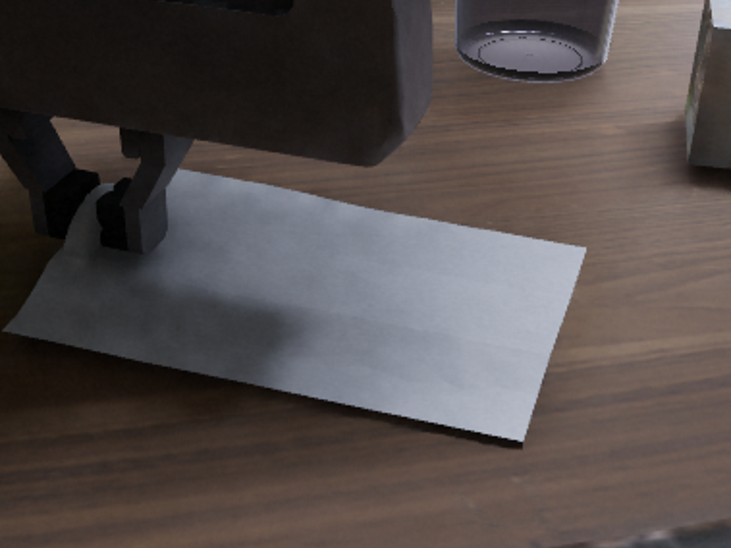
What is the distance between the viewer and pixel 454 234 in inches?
15.03

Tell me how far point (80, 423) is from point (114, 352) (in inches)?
1.12

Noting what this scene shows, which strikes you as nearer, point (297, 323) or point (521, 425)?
point (521, 425)

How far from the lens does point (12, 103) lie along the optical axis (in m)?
0.325

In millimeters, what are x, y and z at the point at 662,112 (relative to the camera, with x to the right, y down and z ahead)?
(122, -66, 475)

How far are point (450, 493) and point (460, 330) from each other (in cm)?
6.3

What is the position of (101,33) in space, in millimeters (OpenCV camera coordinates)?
(-70, -63, 304)

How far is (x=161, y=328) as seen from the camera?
0.328m

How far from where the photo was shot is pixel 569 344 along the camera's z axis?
331 millimetres

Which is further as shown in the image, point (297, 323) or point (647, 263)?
point (647, 263)

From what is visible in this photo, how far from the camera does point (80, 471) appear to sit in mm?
280

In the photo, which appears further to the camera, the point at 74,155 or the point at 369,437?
the point at 74,155

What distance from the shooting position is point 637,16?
1.893 feet

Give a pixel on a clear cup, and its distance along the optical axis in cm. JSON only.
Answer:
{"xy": [556, 4], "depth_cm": 47.1}

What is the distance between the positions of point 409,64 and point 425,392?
0.281 feet

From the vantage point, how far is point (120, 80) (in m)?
0.309

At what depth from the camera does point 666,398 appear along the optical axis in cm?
31.1

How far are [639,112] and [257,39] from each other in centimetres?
23.1

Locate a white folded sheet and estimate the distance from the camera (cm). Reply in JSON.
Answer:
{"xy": [506, 307], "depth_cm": 34.2}
